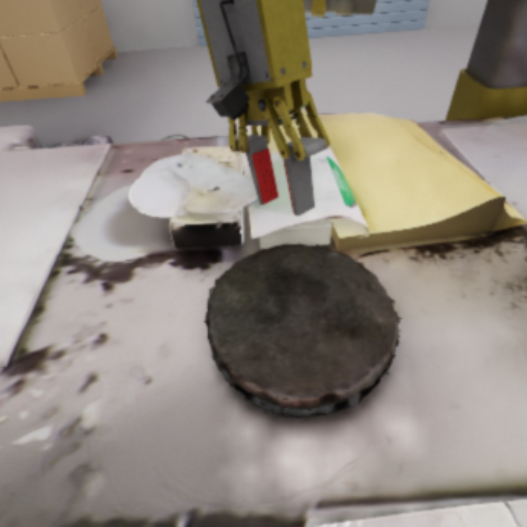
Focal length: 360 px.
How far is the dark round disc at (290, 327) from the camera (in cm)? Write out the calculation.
True size ≈ 19.8 cm
Opposite edges: (211, 346), (393, 304)
Size in pixels = √((393 − 211)² + (346 − 304)²) = 187 px
Distance from the camera = focal length × true size / size in pixels = 360 × 19.8 / 187 = 38.1 cm
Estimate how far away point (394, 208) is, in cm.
52.7
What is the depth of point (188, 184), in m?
0.54
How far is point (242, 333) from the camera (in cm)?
37.4
